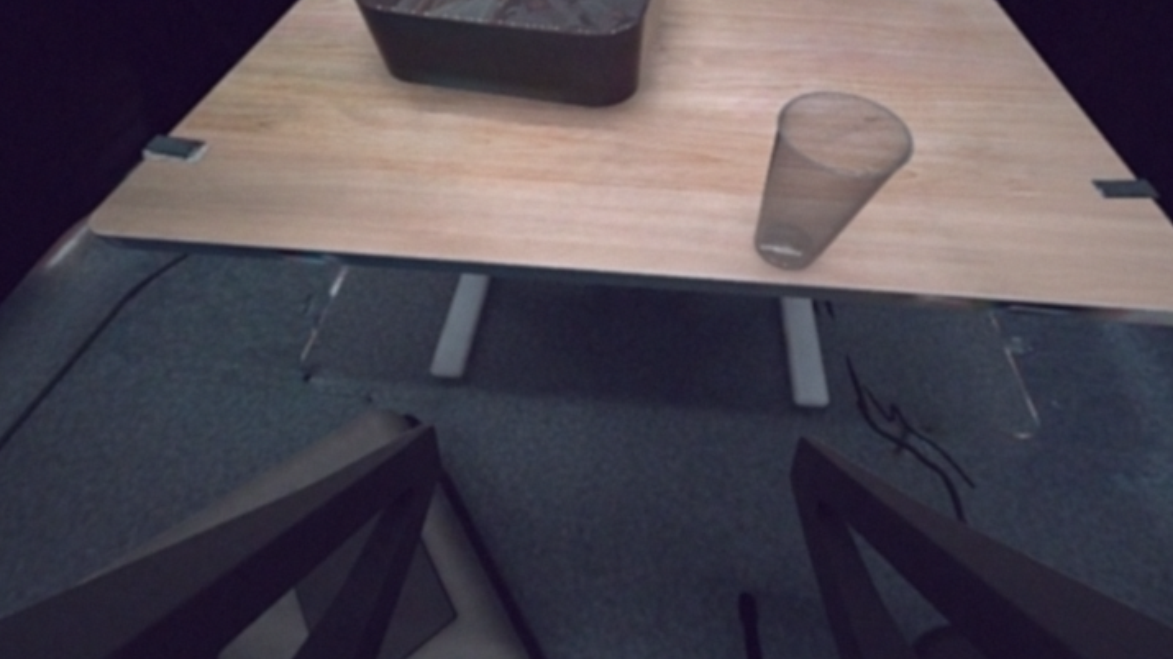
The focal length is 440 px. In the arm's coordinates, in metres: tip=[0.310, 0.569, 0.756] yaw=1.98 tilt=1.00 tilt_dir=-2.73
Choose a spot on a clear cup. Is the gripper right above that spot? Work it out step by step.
Clear cup: at (832, 151)
Spot straight below the gripper: (613, 566)
Error right in the image ≈ 0.131 m
Error up in the image ≈ 0.207 m
Image right, in the arm's axes = (cos(yaw), sin(yaw)) = (cos(1.98), sin(1.98)) = (-0.398, 0.917)
Image up, in the arm's axes = (-sin(yaw), cos(yaw)) = (-0.917, -0.398)
Move = error right * image right + error up * image up = 0.131 * (-0.398, 0.917) + 0.207 * (-0.917, -0.398) = (-0.242, 0.038) m
Goal = tip + move = (0.310, 0.569) + (-0.242, 0.038) = (0.068, 0.607) m
Distance to move = sqrt((-0.242)^2 + 0.038^2) = 0.245 m
Lined up (within 0.02 m)? 0.245 >= 0.02, so no
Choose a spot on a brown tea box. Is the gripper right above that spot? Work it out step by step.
Brown tea box: at (424, 49)
Spot straight below the gripper: (613, 566)
Error right in the image ≈ -0.177 m
Error up in the image ≈ 0.359 m
Image right, in the arm's axes = (cos(yaw), sin(yaw)) = (cos(1.98), sin(1.98)) = (-0.398, 0.917)
Image up, in the arm's axes = (-sin(yaw), cos(yaw)) = (-0.917, -0.398)
Move = error right * image right + error up * image up = -0.177 * (-0.398, 0.917) + 0.359 * (-0.917, -0.398) = (-0.259, -0.305) m
Goal = tip + move = (0.310, 0.569) + (-0.259, -0.305) = (0.051, 0.264) m
Distance to move = sqrt((-0.259)^2 + (-0.305)^2) = 0.400 m
Lined up (within 0.02 m)? 0.400 >= 0.02, so no
